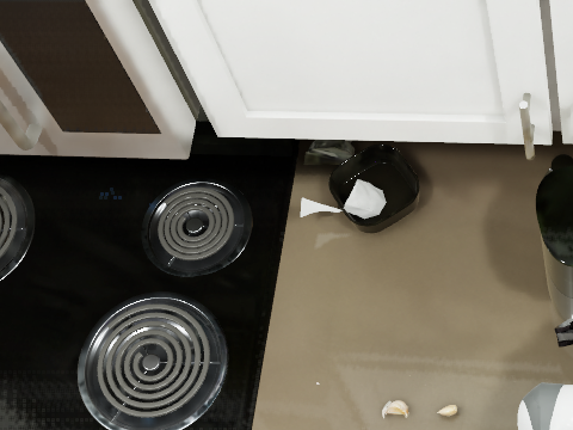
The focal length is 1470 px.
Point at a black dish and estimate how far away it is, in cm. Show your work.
Pixel: (396, 183)
Opposite edges: (342, 210), (410, 165)
Size in pixels = √((410 − 342)² + (210 − 165)²) = 82 px
Real size ≈ 13.4 cm
Distance = focal length × real size / size in pixels = 1470 × 13.4 / 82 = 240.2 cm
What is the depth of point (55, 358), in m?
2.468
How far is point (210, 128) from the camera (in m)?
2.521
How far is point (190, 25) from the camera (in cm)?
178.7
